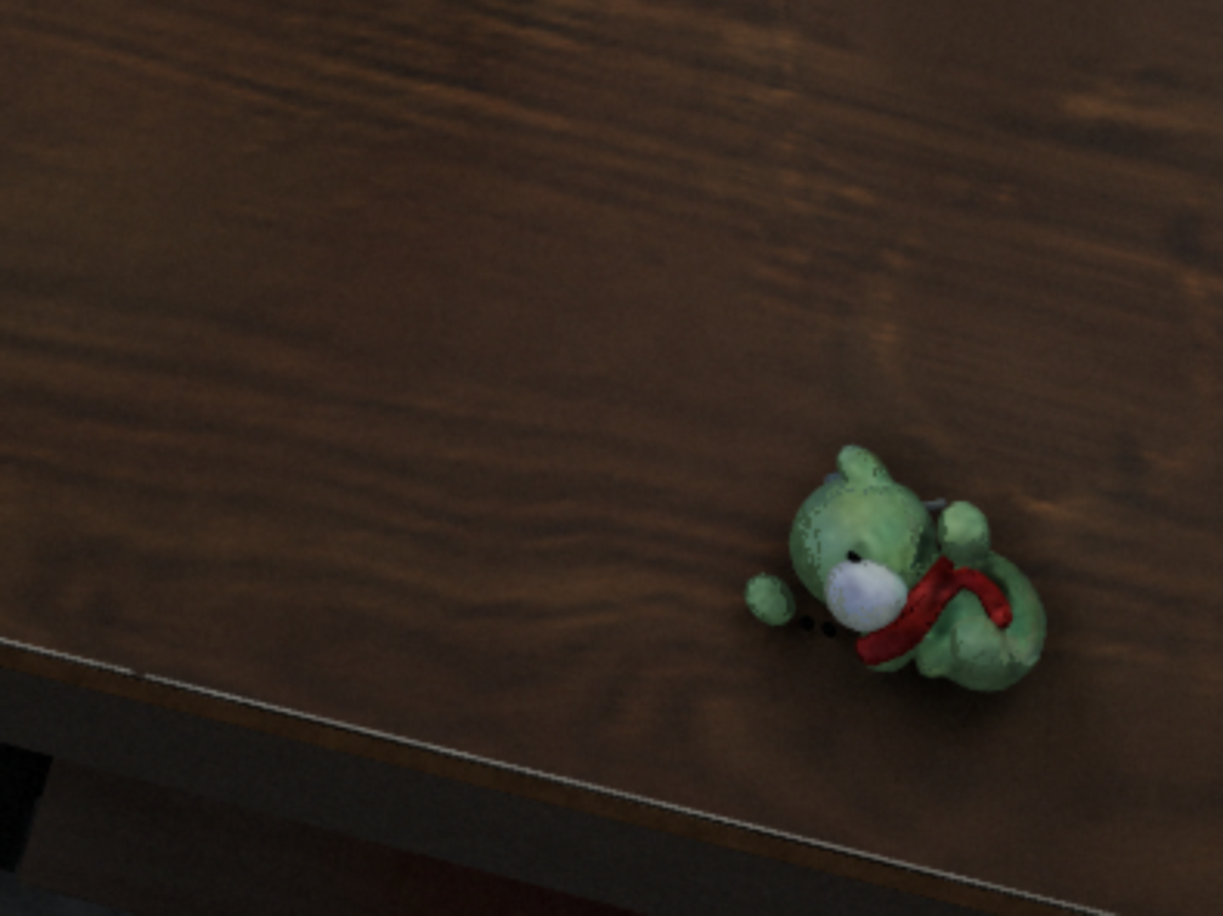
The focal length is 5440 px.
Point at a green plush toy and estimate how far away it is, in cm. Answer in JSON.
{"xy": [843, 555], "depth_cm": 121.8}
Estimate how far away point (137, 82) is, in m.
1.27
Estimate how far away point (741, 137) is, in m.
1.27
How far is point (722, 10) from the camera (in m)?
1.27
